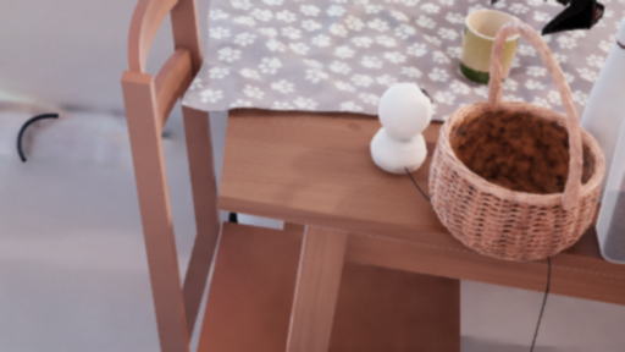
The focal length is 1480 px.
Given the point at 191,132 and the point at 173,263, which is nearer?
the point at 173,263

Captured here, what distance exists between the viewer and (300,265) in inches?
74.82

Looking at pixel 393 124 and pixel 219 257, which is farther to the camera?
pixel 219 257

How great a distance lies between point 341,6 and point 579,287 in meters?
0.585

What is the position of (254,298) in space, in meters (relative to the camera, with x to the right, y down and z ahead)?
(-0.082, 0.174, 2.095)

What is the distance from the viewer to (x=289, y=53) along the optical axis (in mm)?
2072

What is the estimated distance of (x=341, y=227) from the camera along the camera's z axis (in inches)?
71.88

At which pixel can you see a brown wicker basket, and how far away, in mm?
[541,192], 1877 mm

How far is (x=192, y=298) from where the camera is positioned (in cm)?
230.8

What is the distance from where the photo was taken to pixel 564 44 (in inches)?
86.31

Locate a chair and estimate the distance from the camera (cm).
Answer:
[253, 260], 216.0 cm

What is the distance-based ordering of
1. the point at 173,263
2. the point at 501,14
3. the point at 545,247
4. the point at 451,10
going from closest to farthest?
1. the point at 545,247
2. the point at 173,263
3. the point at 501,14
4. the point at 451,10

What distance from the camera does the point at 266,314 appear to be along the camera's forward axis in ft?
6.796

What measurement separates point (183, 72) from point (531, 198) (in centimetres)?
56.7

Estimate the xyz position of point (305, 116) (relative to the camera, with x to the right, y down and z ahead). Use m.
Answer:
(-0.009, -0.079, 1.977)

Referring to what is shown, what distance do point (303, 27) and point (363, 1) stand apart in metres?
0.132

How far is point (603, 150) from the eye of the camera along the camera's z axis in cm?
185.0

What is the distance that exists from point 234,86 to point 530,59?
458 mm

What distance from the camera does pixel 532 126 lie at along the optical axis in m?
1.866
